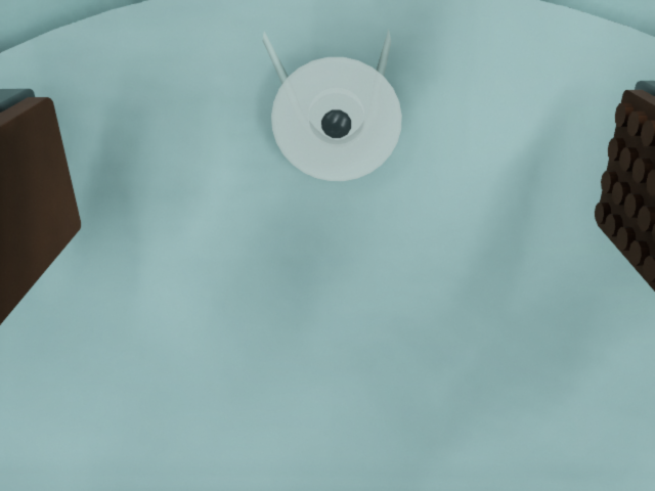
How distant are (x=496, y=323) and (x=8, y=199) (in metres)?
0.111

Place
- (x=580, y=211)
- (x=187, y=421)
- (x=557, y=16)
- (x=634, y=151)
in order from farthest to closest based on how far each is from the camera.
1. (x=187, y=421)
2. (x=580, y=211)
3. (x=557, y=16)
4. (x=634, y=151)

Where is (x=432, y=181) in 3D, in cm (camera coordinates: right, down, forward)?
(2.2, -1.3, 12.7)

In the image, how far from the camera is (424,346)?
0.150m

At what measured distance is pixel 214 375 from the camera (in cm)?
15.7

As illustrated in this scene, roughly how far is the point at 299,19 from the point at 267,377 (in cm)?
8.9

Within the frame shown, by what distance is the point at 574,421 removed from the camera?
16.2 centimetres

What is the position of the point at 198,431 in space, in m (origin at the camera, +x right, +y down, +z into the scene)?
(-0.036, 0.051, 0.167)

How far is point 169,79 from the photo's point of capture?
0.117 metres

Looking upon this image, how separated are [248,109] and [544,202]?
0.213ft

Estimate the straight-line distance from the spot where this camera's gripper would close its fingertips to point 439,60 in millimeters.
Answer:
30

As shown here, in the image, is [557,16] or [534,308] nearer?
[557,16]

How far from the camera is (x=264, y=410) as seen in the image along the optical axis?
16.2 cm

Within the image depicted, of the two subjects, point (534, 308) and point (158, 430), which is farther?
point (158, 430)

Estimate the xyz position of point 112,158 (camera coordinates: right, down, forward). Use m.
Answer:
(-0.045, -0.018, 0.126)

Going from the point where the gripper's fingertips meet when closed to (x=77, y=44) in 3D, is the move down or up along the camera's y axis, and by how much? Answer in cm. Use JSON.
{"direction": "up", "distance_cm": 2.0}

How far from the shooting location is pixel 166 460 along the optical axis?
17.3 centimetres

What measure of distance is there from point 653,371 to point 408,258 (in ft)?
0.234

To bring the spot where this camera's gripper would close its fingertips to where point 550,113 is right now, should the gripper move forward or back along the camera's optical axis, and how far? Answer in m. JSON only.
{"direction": "forward", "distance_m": 0.019}

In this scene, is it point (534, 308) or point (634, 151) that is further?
point (534, 308)

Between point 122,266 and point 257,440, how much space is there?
6.3 centimetres

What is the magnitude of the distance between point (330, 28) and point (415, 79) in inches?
0.74

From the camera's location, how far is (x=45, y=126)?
0.264 ft

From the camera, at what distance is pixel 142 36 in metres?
0.113

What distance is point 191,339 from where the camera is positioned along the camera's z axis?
0.151 metres

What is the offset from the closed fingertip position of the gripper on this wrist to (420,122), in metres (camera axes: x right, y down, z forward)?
(0.017, -0.006, 0.021)

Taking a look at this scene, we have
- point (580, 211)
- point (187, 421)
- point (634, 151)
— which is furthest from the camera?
point (187, 421)
